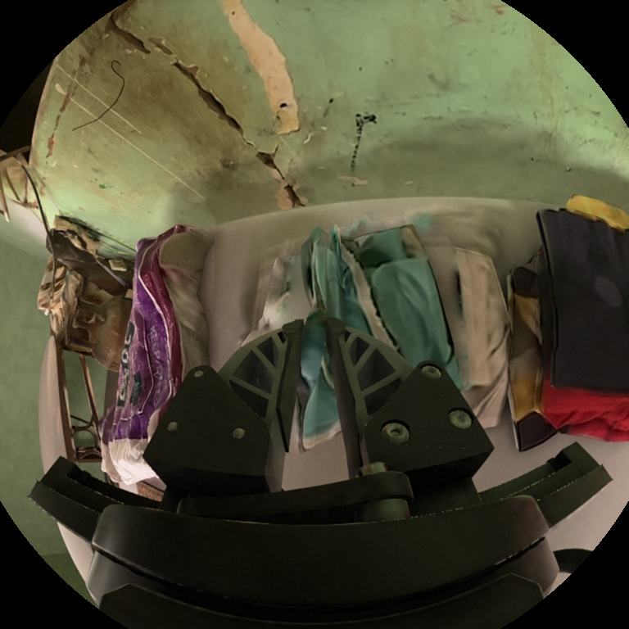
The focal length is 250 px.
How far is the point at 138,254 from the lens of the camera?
0.297 m

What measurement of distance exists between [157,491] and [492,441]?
45.4 centimetres

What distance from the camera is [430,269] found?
0.583 feet

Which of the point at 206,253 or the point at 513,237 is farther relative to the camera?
the point at 206,253

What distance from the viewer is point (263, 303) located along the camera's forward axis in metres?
0.279

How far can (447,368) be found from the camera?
6.15 inches

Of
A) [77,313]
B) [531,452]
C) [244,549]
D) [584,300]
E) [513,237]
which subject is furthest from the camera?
[77,313]

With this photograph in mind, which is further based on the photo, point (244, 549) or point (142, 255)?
point (142, 255)

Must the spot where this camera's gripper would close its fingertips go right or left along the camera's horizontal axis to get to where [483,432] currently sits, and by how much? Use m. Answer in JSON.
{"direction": "right", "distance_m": 0.034}

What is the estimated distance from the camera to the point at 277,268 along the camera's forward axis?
24.9cm

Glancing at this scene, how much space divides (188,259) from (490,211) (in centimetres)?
36.5

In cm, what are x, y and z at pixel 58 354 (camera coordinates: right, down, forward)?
(-87.7, 13.6, 53.5)

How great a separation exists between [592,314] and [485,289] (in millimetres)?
91

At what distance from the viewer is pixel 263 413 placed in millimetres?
66

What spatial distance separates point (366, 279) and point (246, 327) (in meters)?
0.152

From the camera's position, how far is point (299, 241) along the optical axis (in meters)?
0.280

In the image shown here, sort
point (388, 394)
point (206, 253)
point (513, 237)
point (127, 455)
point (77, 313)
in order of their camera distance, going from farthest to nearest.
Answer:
point (77, 313) → point (206, 253) → point (127, 455) → point (513, 237) → point (388, 394)

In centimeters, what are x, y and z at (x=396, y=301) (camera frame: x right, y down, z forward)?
(6.2, -1.0, 18.3)

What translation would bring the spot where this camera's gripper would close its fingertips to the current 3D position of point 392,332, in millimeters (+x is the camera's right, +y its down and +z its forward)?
(57, 4, 55)

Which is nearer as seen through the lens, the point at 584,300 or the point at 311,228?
the point at 584,300

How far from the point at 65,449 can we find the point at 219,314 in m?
0.646

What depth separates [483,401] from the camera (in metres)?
0.143

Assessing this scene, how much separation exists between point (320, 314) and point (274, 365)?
1.23 inches

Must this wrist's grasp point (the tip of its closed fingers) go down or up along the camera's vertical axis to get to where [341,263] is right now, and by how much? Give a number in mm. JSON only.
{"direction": "up", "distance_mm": 52}

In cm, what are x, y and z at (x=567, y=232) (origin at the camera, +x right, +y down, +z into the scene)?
(19.8, -6.4, 11.7)

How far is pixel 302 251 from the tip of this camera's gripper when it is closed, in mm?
50

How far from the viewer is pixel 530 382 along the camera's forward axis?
0.450 feet
